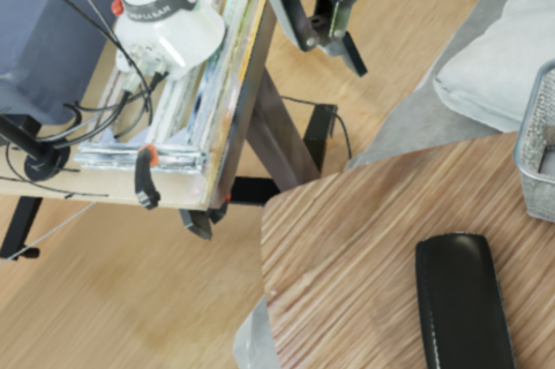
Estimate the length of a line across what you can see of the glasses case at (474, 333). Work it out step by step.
Actual span ≈ 6.4 cm
Endpoints: (422, 343), (508, 327)
Span in pixels = √((508 − 422)² + (343 − 327)²) = 87 px
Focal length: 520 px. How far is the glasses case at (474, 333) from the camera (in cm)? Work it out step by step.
Depth = focal length × actual span ÷ span in pixels = 520 × 6.4 ÷ 87 = 38.3 cm
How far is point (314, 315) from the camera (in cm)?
46.4
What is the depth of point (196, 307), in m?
1.61
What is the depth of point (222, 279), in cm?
163.0
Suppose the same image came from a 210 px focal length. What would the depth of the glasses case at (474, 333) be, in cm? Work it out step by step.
Depth = focal length × actual span ÷ span in pixels = 210 × 6.4 ÷ 87 = 15.4 cm
